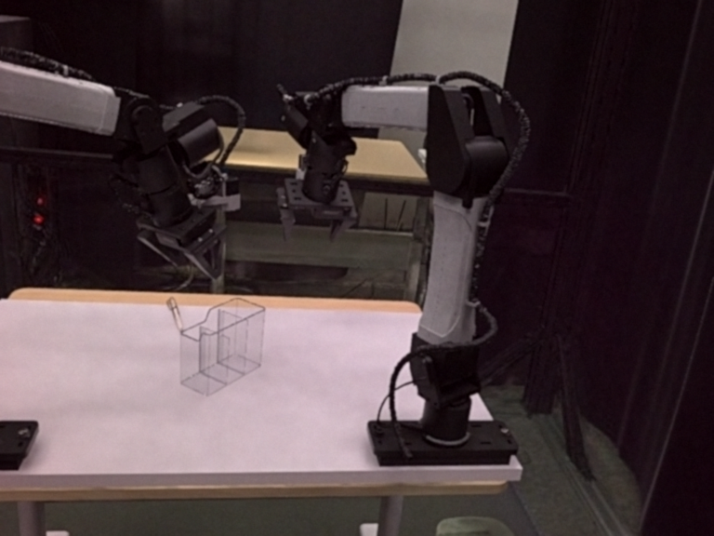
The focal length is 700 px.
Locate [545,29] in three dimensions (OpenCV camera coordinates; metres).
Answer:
(0.547, -0.693, 2.047)

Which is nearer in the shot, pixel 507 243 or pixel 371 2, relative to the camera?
pixel 507 243

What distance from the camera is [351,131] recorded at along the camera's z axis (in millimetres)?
1031

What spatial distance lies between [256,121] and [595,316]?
155.9cm

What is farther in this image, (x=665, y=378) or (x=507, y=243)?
(x=507, y=243)

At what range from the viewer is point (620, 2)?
1862 millimetres

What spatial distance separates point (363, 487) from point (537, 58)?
1.56 m

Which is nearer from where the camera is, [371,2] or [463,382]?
[463,382]

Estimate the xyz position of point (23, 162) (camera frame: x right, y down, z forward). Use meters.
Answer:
(-0.886, -0.280, 1.871)

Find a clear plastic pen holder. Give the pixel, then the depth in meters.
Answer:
[219,348], 1.023 meters

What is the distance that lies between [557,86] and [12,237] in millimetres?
1816

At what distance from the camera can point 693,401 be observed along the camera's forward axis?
161.9 centimetres

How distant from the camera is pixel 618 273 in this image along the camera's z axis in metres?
2.17

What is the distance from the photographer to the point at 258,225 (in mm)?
2655

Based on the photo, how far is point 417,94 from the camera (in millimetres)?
861

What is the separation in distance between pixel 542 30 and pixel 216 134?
141.3 cm

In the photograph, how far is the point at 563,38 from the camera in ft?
6.75

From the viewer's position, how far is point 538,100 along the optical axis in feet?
6.94
